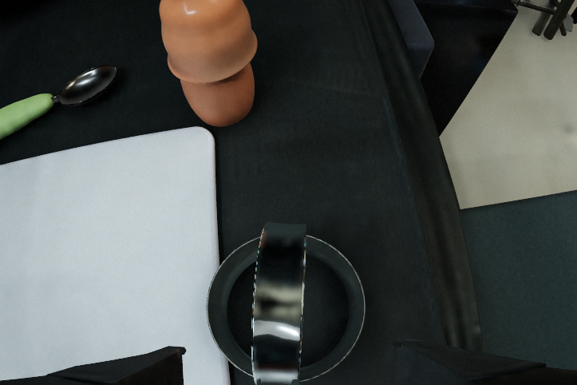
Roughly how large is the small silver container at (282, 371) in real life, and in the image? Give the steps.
True size ≈ 5.7 cm
Opposite edges: (230, 363), (341, 252)
Apparent size = √((341 − 230)² + (363 − 252)²) = 157 px
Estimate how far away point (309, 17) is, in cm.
20.9
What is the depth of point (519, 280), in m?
0.308
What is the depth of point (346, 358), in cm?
13.9
